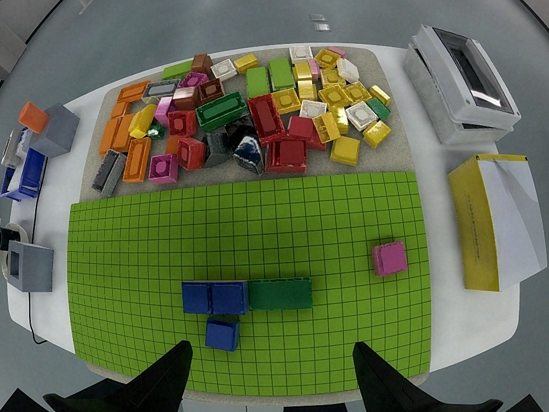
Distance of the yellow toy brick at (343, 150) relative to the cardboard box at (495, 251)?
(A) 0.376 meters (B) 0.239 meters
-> B
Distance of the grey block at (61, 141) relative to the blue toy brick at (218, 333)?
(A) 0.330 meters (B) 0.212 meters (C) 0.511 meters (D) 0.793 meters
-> C
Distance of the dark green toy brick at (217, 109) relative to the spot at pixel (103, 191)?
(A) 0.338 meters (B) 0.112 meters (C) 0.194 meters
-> C
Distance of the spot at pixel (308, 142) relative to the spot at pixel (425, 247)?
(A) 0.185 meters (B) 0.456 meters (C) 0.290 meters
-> A
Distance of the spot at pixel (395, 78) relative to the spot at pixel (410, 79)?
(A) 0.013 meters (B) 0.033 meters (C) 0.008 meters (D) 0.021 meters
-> B
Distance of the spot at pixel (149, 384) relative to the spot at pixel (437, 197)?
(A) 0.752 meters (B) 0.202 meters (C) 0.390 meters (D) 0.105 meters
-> C
